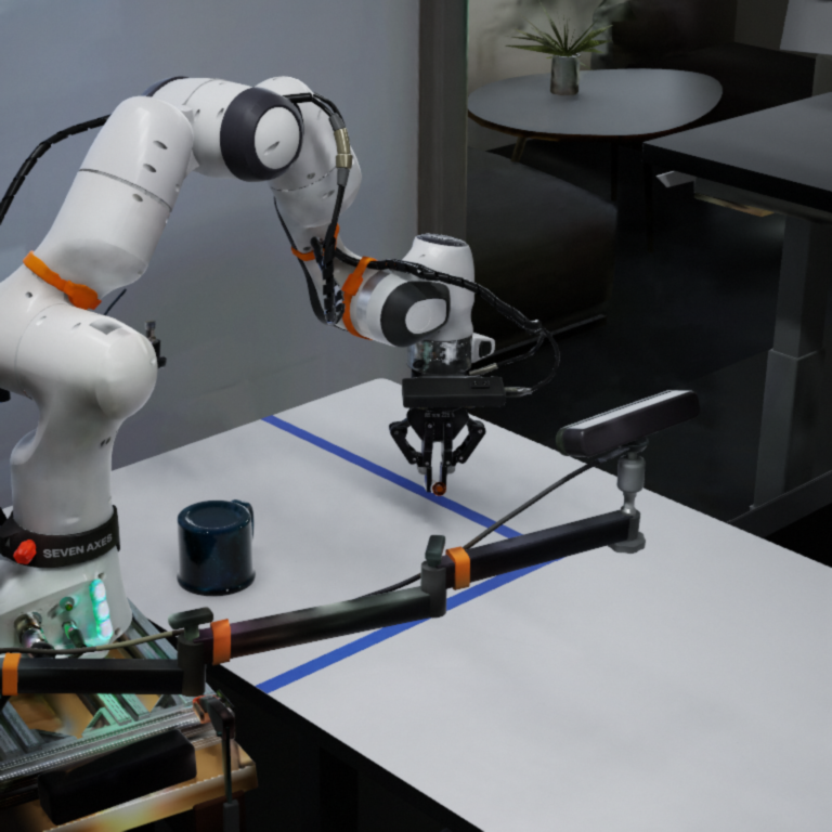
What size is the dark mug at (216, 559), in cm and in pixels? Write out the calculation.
Actual size ≈ 13.0 cm
Opposite edges: (216, 500), (216, 595)
Size in pixels = 595 - 500 = 95 px
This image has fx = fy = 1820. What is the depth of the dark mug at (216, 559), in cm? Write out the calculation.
Distance = focal length × actual size / size in pixels = 1820 × 13.0 / 95 = 249.1 cm
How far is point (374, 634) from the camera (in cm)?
229.1
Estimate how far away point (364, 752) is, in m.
2.05
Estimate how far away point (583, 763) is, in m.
2.04
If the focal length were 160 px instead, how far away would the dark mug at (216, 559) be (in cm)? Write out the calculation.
Distance = focal length × actual size / size in pixels = 160 × 13.0 / 95 = 21.9 cm
